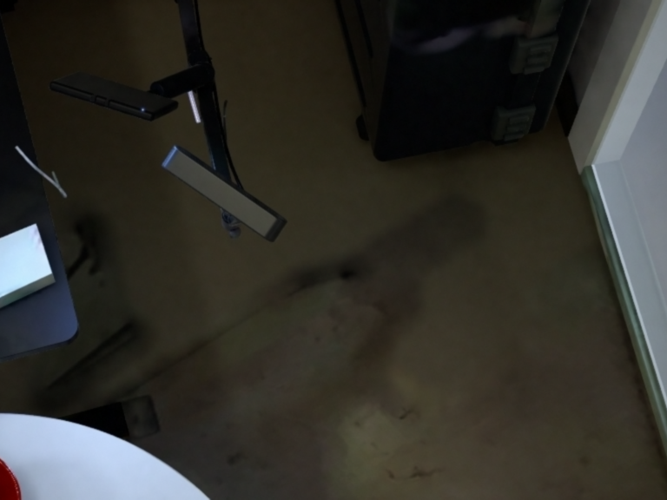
Figure out whether the spot at (x=56, y=135) or the white box located at (x=15, y=267) is nearer the camera. The closer one is the white box located at (x=15, y=267).
Which is farther away in this picture, the spot at (x=140, y=116) or the spot at (x=118, y=450)? My answer is the spot at (x=118, y=450).
How far back from the lens is the spot at (x=435, y=226)? [meters] 3.55 m, roughly.
Along the viewing direction, how far away is the spot at (x=185, y=338)? [meters] 3.43 m.
please estimate depth for the spot at (x=154, y=145)
[meters] 3.59 m.
Depth estimate for the spot at (x=459, y=146), please. [meters] 3.52 m or so.
